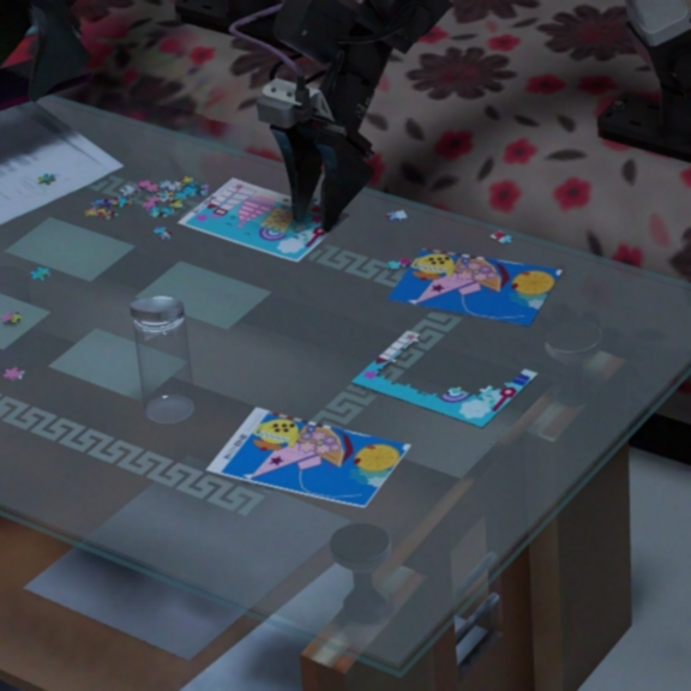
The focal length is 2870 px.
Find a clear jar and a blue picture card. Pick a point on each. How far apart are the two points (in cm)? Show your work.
Clear jar: at (158, 346), depth ≈ 278.1 cm
Blue picture card: at (295, 463), depth ≈ 276.0 cm
Gap in the image plane ≈ 17.3 cm
Depth gap = 278.1 - 276.0 = 2.1 cm
Straight-line distance = √(gap in the image plane² + depth gap²) = √(17.3² + 2.1²) = 17.4 cm
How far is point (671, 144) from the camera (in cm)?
317.1
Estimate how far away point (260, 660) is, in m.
3.01
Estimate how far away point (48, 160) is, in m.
3.28
